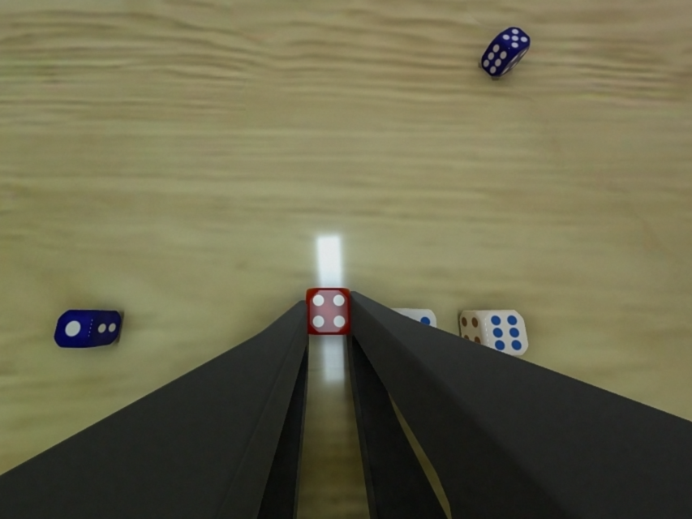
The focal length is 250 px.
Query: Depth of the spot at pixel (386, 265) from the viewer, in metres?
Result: Around 0.098 metres.
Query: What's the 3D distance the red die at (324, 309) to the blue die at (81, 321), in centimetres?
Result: roughly 7.9 centimetres
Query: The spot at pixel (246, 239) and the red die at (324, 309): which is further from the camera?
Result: The spot at pixel (246, 239), I'd say.
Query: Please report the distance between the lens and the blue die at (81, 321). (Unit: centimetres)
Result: The blue die at (81, 321) sits about 6.9 centimetres away.
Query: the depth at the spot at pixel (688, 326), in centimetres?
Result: It's 10.5 centimetres away.
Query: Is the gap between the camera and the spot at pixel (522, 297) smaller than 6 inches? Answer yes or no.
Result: yes
